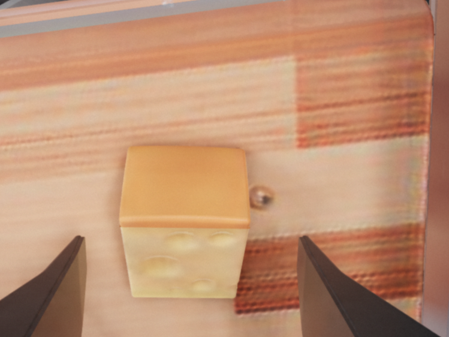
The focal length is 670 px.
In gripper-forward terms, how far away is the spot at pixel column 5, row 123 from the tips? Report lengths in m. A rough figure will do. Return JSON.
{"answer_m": 0.02}
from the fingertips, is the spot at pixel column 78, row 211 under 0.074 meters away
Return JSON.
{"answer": true}
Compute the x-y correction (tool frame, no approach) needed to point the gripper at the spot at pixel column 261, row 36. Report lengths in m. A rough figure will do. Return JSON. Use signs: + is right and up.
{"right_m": 0.02, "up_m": 0.06}
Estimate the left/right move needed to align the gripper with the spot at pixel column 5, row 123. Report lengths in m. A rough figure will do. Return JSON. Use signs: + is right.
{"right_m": -0.06}
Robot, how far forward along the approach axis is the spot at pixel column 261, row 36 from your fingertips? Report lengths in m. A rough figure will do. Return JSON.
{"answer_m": 0.02}
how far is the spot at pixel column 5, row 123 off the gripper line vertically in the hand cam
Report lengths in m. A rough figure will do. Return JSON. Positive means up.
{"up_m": 0.04}
